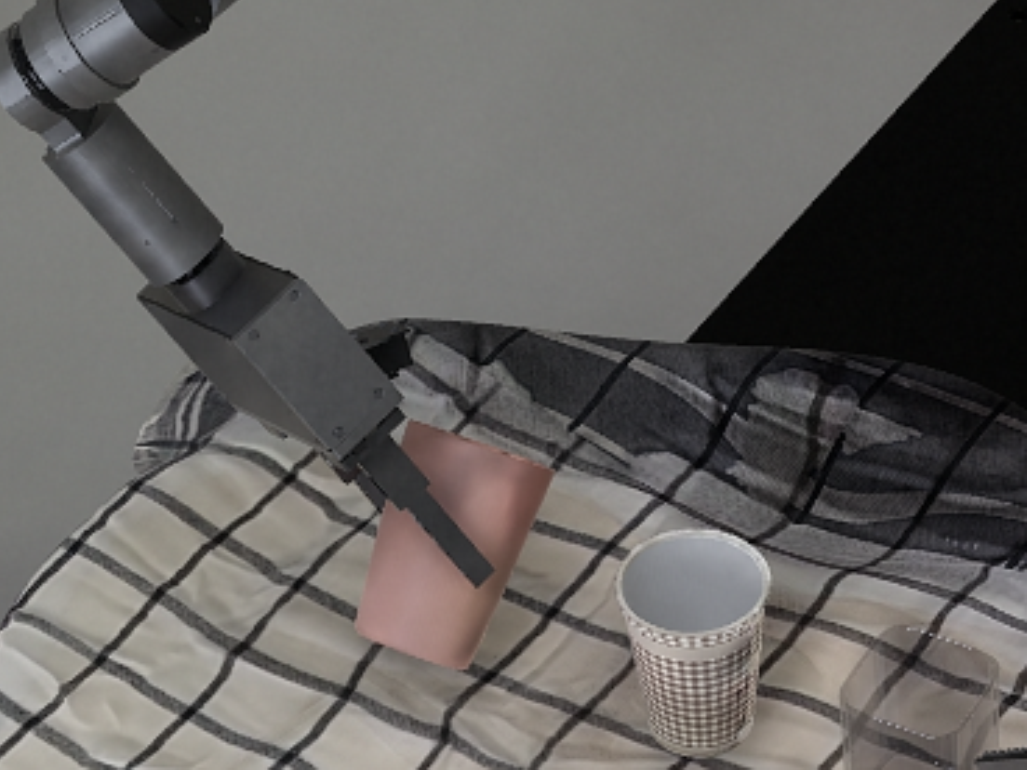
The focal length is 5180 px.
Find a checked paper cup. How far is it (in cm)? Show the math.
Pixel: (693, 606)
Endpoints: (692, 530), (692, 756)
Apparent span = 756 − 530 = 226 px
Real span ≈ 10.8 cm
Distance = focal length × real span / apparent span = 5180 × 10.8 / 226 = 247.5 cm
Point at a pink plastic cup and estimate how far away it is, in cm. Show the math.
Pixel: (431, 590)
Endpoints: (411, 655), (482, 444)
Apparent span = √((482 − 411)² + (655 − 444)²) = 223 px
Real span ≈ 10.6 cm
Distance = focal length × real span / apparent span = 5180 × 10.6 / 223 = 246.2 cm
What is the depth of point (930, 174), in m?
3.02
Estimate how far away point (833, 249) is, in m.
2.98
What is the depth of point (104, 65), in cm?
234.9
